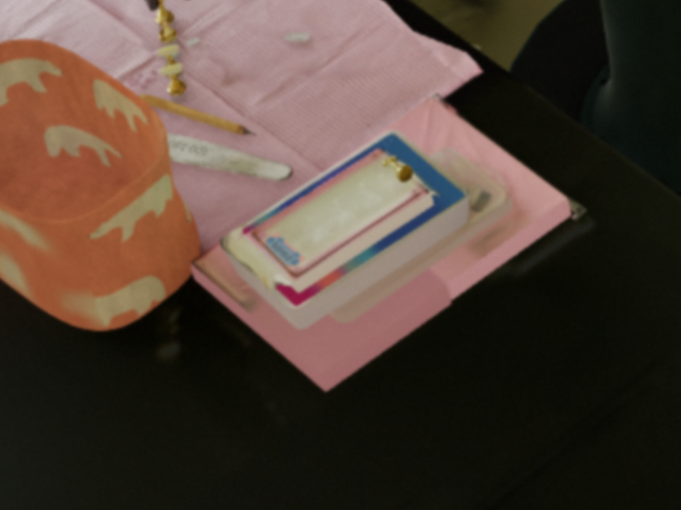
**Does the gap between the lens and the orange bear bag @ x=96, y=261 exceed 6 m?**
no

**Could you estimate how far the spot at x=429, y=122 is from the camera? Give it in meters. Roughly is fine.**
The depth is 3.0 m.

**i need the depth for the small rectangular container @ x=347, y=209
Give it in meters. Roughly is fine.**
It's about 2.8 m away.

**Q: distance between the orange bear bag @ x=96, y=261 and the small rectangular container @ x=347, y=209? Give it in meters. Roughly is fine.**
Approximately 0.2 m.

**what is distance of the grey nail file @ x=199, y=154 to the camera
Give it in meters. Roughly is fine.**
Approximately 3.0 m.

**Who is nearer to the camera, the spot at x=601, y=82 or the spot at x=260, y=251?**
The spot at x=260, y=251, it seems.

